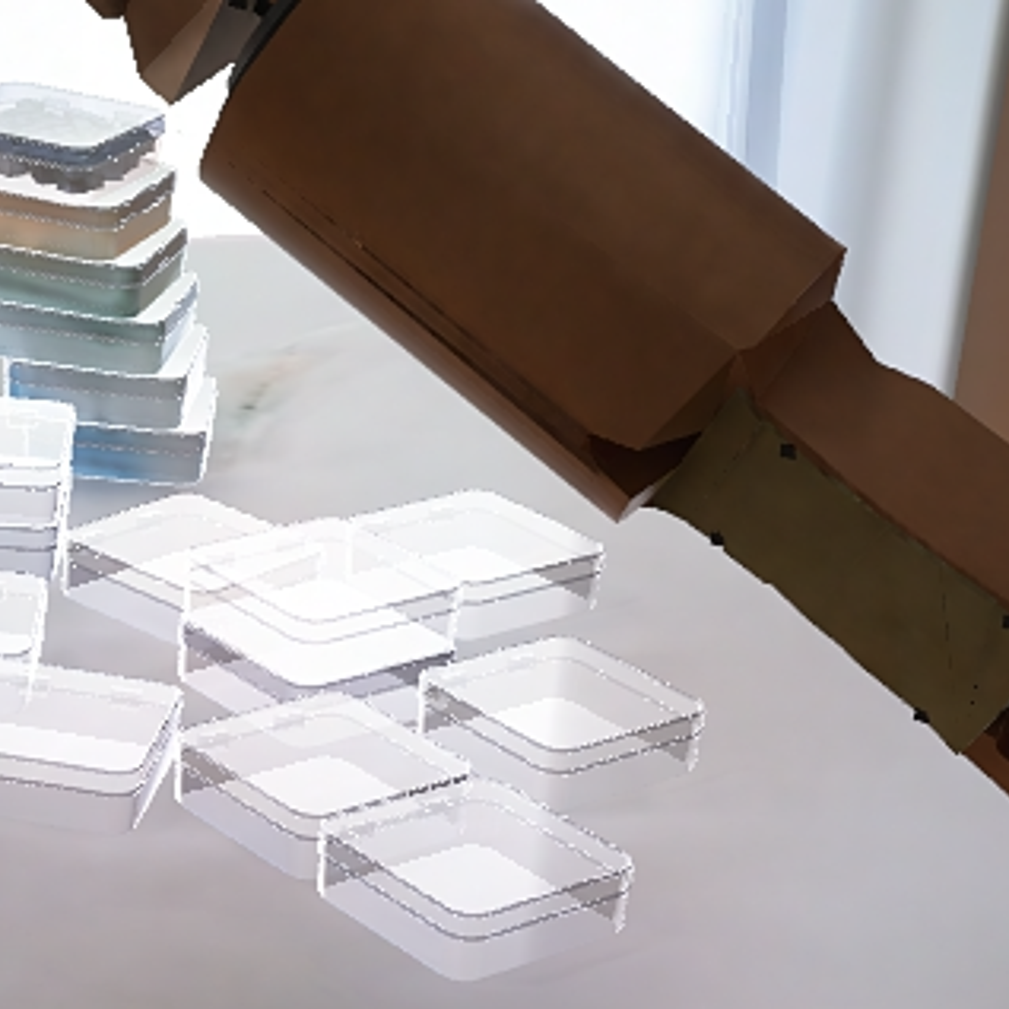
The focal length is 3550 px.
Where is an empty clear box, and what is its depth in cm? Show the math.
Pixel: (499, 893)
Edges: (348, 913), (603, 840)
Size in pixels = √((603 − 348)² + (913 − 840)²) = 265 px
True size ≈ 6.2 cm
Depth = focal length × true size / size in pixels = 3550 × 6.2 / 265 = 83.1 cm
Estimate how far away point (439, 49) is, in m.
0.574
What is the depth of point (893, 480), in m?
0.572
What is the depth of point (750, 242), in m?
0.570
